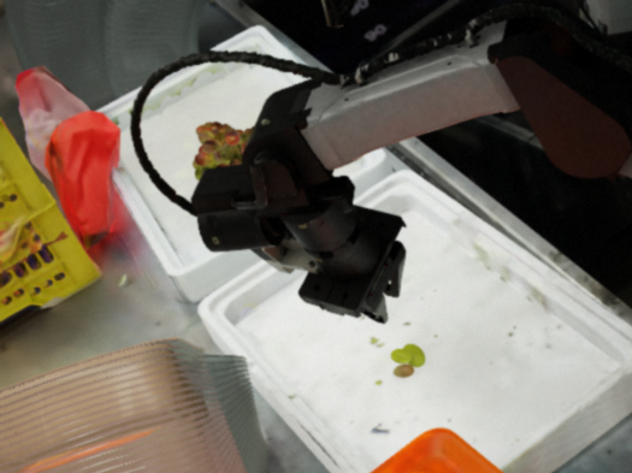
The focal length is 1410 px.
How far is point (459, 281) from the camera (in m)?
1.53
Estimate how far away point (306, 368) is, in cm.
150.3
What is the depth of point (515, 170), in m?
1.77
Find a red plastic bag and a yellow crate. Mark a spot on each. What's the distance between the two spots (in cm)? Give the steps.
Red plastic bag: at (84, 199), depth ~ 180.1 cm
Yellow crate: at (65, 256), depth ~ 175.5 cm
Gap across the image ~ 7.4 cm
Depth gap = 180.1 - 175.5 = 4.6 cm
Total distance = sqrt(gap across the image**2 + depth gap**2) = sqrt(7.4**2 + 4.6**2) = 8.7 cm
